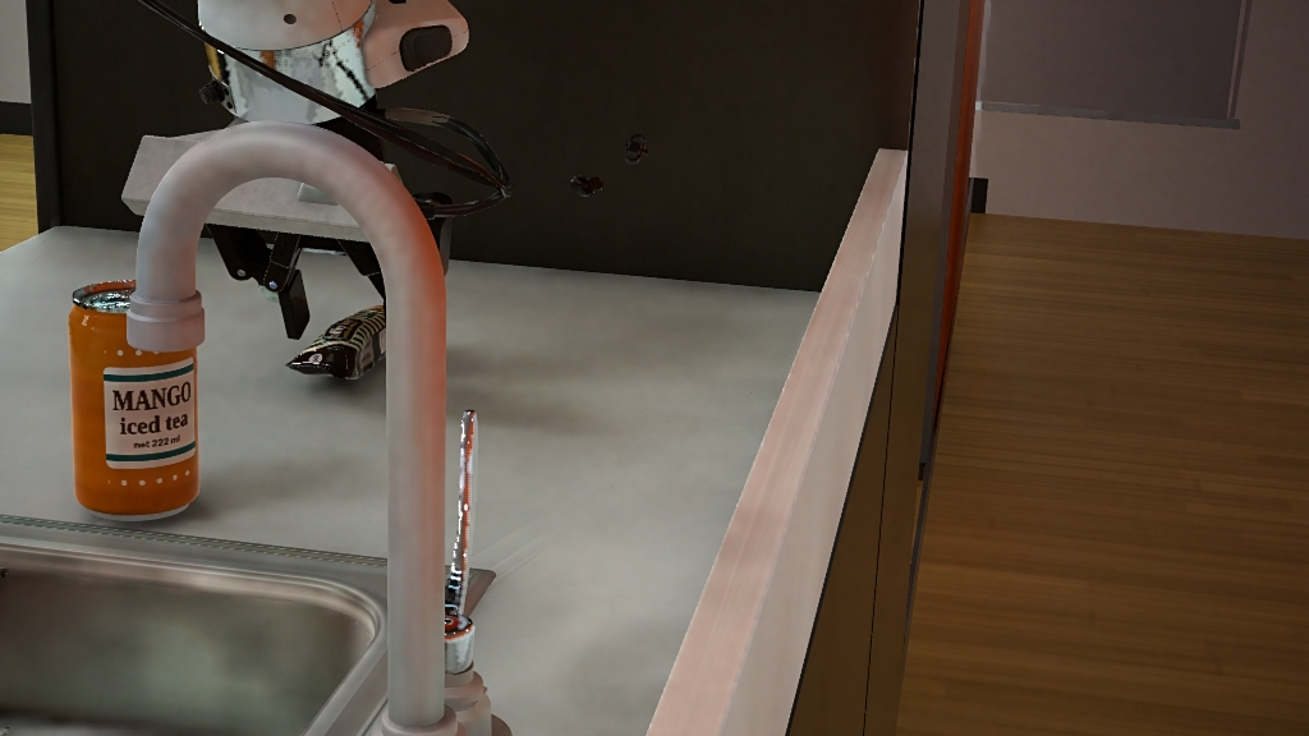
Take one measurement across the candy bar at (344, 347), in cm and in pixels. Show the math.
Real size ≈ 3.3 cm
Opposite edges: (327, 328), (365, 372)
Size in pixels = √((365 - 327)² + (372 - 328)²) = 58 px
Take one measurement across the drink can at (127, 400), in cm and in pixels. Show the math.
Real size ≈ 5.7 cm
Opposite edges: (71, 402), (198, 398)
Size in pixels = √((198 - 71)² + (402 - 398)²) = 127 px
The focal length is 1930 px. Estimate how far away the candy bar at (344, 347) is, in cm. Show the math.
Depth = focal length × real size / size in pixels = 1930 × 3.3 / 58 = 109.8 cm
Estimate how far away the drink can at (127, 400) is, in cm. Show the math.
Depth = focal length × real size / size in pixels = 1930 × 5.7 / 127 = 86.6 cm
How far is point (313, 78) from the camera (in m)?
0.959
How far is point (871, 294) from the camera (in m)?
1.026
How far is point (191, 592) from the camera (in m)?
0.855
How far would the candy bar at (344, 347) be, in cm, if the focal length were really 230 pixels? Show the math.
Depth = focal length × real size / size in pixels = 230 × 3.3 / 58 = 13.1 cm
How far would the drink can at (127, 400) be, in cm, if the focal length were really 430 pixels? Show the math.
Depth = focal length × real size / size in pixels = 430 × 5.7 / 127 = 19.3 cm
